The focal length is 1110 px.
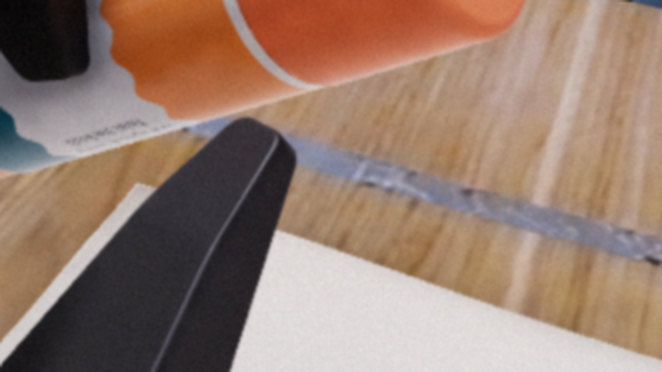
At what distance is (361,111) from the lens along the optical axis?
526mm

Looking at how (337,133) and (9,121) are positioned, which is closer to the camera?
(9,121)

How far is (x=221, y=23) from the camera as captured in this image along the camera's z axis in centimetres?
13.2

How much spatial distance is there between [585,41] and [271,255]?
0.26 meters

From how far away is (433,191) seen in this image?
1.588 ft

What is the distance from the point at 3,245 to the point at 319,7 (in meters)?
0.34

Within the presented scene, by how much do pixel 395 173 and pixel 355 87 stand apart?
0.224ft

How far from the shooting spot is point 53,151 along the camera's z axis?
166mm

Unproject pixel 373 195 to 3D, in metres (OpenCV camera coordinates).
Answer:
(0.018, 0.004, 0.478)

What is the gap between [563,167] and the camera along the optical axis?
50.7cm

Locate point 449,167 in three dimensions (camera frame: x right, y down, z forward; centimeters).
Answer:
(5.3, -0.9, 49.9)

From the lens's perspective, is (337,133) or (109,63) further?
(337,133)

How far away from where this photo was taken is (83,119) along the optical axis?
0.508 ft

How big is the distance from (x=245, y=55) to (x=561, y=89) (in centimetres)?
44.4

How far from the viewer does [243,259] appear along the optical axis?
0.380 feet

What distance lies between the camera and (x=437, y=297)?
1.350 ft

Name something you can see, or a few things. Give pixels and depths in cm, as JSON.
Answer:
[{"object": "orange glue stick", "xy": [161, 79], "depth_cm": 14.3}]
